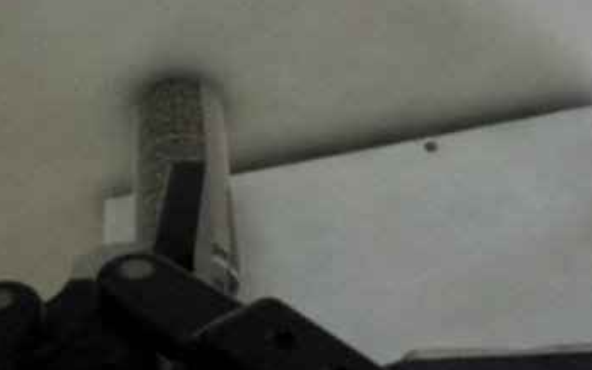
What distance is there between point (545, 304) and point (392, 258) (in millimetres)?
92

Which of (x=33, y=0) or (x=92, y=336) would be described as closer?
(x=92, y=336)

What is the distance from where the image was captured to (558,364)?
10.0 centimetres

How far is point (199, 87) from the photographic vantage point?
0.511m

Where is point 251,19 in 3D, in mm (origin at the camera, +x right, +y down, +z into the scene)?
(-27, -102, 497)

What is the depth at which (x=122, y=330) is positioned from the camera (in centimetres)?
11.1

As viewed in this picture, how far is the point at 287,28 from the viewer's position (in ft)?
1.658

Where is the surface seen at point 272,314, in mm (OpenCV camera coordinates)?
(-3, 15, 97)

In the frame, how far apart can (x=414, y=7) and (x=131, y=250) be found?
41.1cm

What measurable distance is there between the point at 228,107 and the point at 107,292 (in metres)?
0.438

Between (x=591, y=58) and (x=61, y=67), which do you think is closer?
(x=61, y=67)

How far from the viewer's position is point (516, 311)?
46.0cm

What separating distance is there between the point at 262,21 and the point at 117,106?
0.112 meters

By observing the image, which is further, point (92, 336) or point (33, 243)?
point (33, 243)

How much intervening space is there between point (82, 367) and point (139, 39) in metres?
0.406

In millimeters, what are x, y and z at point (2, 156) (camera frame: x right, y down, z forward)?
(-197, -19, 544)

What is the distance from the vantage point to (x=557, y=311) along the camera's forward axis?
0.457 metres

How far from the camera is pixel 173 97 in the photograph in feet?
1.628

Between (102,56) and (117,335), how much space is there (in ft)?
1.354

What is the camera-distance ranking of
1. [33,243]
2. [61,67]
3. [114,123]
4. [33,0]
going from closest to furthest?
1. [33,0]
2. [61,67]
3. [114,123]
4. [33,243]

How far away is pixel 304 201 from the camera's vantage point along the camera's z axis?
54.0 centimetres

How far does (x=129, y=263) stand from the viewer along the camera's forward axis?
11.5cm

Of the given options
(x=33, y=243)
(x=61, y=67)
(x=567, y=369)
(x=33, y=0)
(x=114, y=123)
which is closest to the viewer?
(x=567, y=369)
